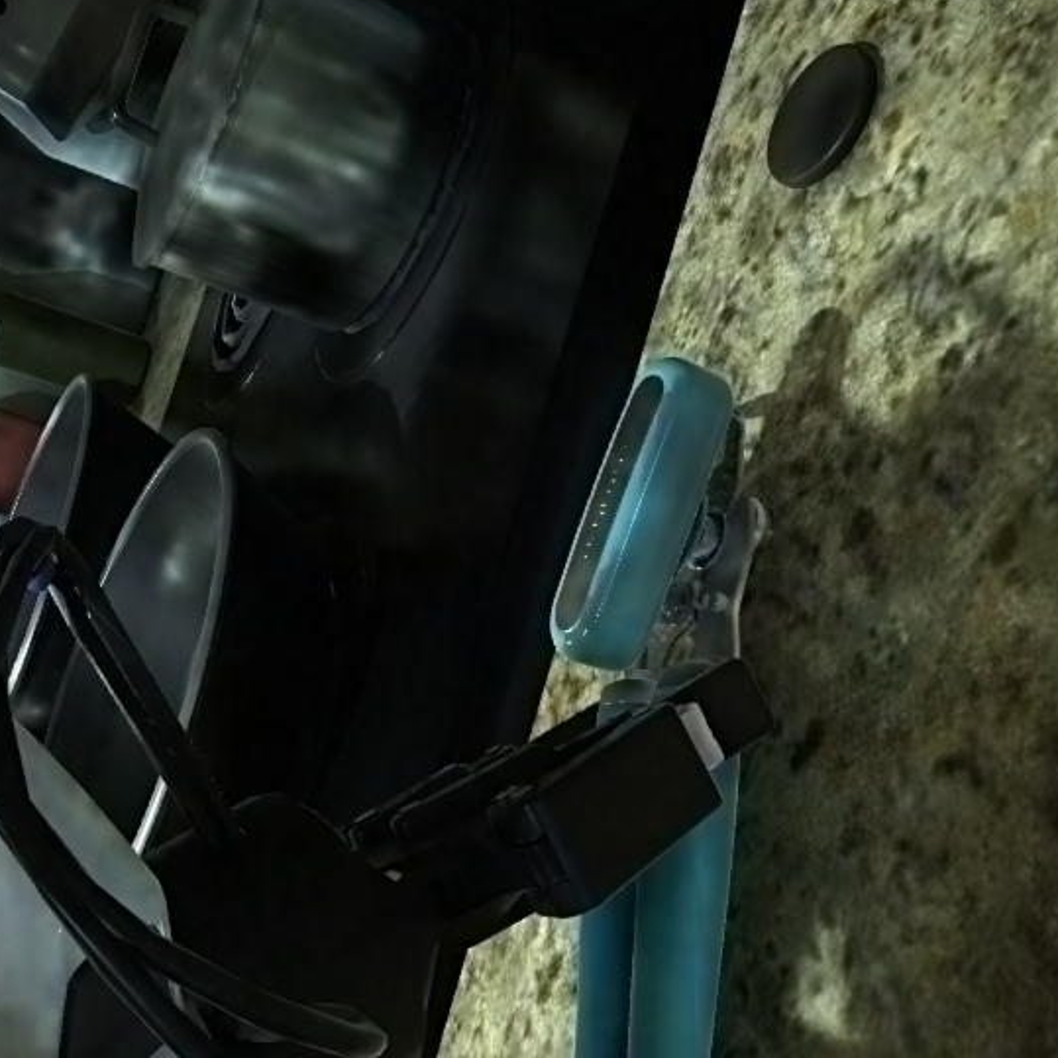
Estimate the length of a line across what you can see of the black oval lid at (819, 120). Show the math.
True size: about 4.8 cm
Edges: (787, 186), (857, 45)
Apparent size = sqrt((857 - 787)^2 + (186 - 45)^2) = 157 px
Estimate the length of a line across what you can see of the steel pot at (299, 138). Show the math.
True size: about 11.3 cm
Edges: (231, 100), (441, 181)
Apparent size = sqrt((441 - 231)^2 + (181 - 100)^2) = 225 px
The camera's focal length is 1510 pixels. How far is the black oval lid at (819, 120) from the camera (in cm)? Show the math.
Depth = focal length * true size / apparent size = 1510 * 4.8 / 157 = 46.2 cm
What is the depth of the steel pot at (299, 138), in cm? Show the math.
Depth = focal length * true size / apparent size = 1510 * 11.3 / 225 = 75.8 cm
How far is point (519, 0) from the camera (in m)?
0.779
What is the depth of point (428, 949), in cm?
33.3
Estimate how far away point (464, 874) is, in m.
0.340
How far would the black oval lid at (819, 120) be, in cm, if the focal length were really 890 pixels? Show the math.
Depth = focal length * true size / apparent size = 890 * 4.8 / 157 = 27.2 cm
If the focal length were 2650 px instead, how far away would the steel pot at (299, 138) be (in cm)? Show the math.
Depth = focal length * true size / apparent size = 2650 * 11.3 / 225 = 133.1 cm
